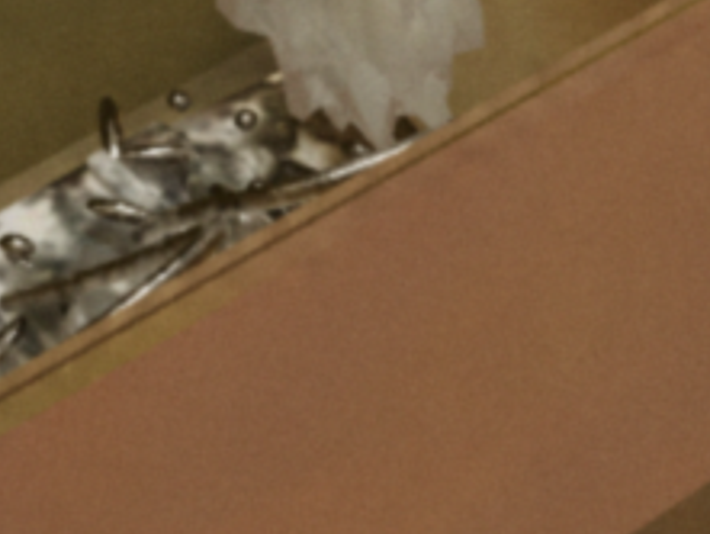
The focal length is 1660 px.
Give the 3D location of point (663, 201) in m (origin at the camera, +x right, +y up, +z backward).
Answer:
(0.026, 0.005, -0.140)

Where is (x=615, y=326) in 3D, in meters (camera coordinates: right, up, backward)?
(0.023, -0.005, -0.146)

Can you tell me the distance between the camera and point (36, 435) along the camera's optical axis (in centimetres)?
11.4

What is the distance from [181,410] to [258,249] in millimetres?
13

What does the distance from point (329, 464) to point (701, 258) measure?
0.129ft

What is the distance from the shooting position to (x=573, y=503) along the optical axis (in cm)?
15.9

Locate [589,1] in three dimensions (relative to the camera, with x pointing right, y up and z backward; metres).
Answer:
(0.029, 0.033, -0.207)

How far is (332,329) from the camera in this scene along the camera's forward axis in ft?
0.41

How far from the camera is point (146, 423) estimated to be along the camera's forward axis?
4.69 inches

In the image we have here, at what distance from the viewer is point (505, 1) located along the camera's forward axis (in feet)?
0.74

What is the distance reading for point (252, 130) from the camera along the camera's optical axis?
27.1cm

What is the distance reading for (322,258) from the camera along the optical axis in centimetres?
12.0

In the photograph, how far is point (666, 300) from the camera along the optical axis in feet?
0.49

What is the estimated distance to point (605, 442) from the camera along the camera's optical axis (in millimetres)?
156
